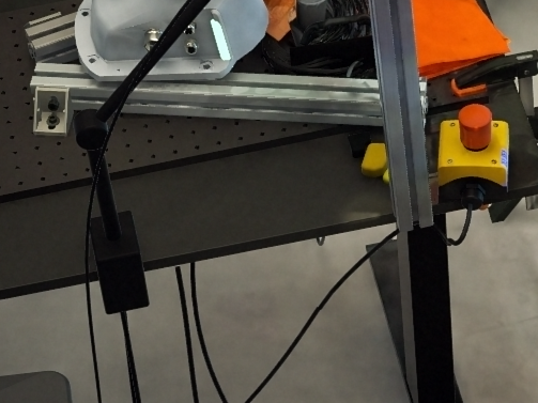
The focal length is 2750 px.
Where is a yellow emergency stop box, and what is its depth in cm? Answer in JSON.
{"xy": [474, 166], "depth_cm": 305.3}
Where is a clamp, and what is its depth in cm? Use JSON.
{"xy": [522, 61], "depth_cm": 318.6}
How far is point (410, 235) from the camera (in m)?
3.486
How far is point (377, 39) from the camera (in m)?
2.864
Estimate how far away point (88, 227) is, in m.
2.889
